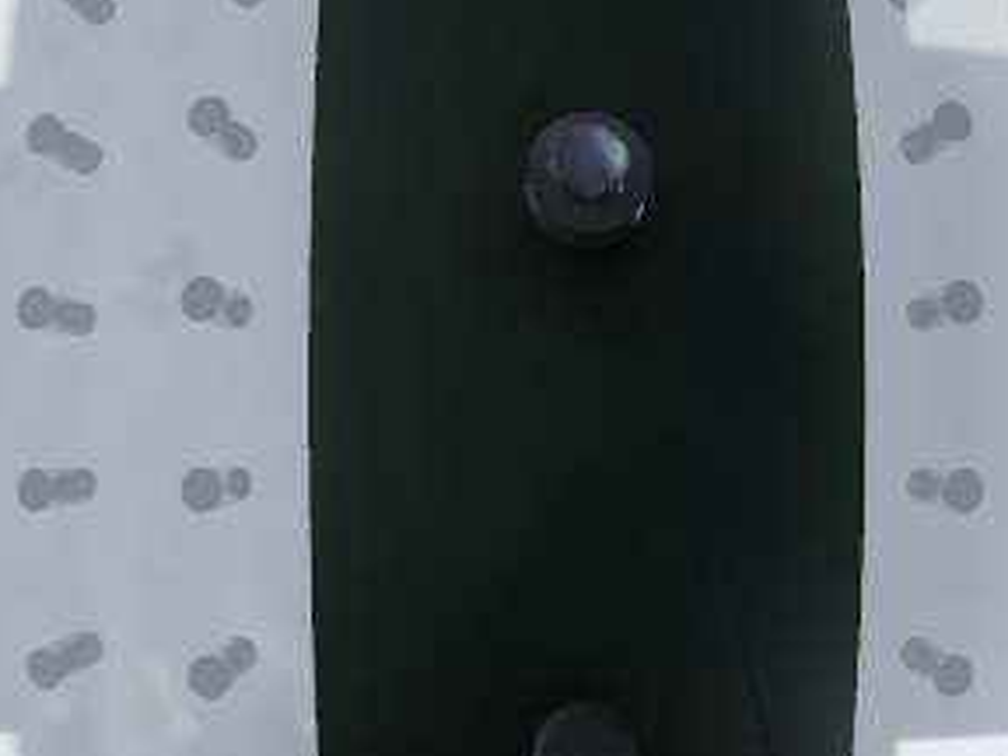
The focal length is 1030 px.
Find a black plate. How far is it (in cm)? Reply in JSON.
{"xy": [617, 383], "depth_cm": 12.4}
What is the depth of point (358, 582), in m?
0.13
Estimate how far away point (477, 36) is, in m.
0.12
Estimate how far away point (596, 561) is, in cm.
12.5
